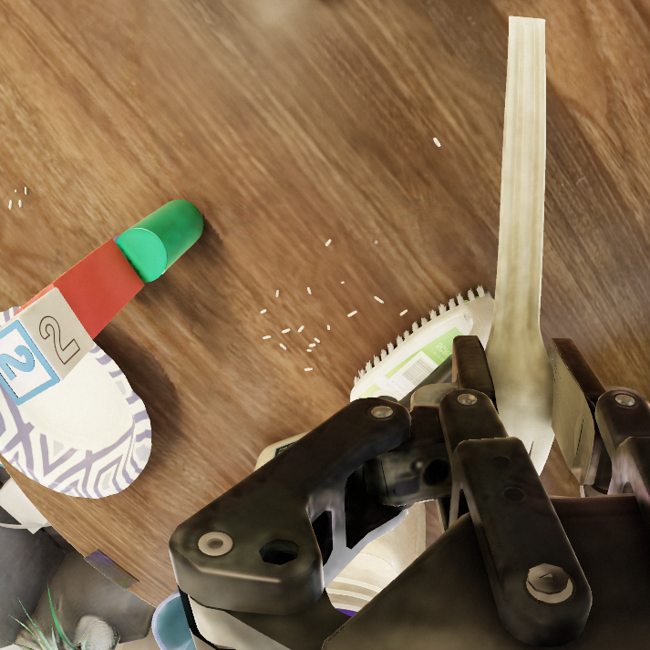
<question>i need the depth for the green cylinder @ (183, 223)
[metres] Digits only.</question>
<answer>0.303</answer>
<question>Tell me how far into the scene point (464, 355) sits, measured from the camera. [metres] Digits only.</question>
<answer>0.146</answer>
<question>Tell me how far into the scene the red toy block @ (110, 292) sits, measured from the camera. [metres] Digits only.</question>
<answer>0.256</answer>
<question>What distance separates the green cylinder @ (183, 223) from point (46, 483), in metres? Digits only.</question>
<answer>0.232</answer>
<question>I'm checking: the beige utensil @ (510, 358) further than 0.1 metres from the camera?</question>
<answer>yes</answer>
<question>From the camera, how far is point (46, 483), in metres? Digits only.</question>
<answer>0.389</answer>
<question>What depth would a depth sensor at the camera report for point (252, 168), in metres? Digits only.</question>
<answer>0.314</answer>
